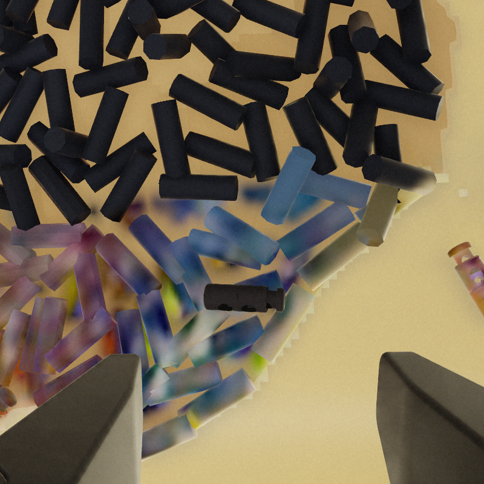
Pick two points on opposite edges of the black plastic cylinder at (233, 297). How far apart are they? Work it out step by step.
Physical span ~ 2.4 cm
Edges: (203, 296), (285, 300)
Span in pixels = sqrt((285 - 203)**2 + (300 - 296)**2) = 82 px
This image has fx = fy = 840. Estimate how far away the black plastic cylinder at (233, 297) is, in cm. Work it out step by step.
Distance from the camera = focal length * physical span / span in pixels = 840 * 2.4 / 82 = 24.6 cm
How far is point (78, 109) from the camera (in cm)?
26.9
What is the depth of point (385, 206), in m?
0.243
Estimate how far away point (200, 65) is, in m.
0.263
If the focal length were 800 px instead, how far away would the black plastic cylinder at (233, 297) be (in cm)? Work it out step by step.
Distance from the camera = focal length * physical span / span in pixels = 800 * 2.4 / 82 = 23.4 cm
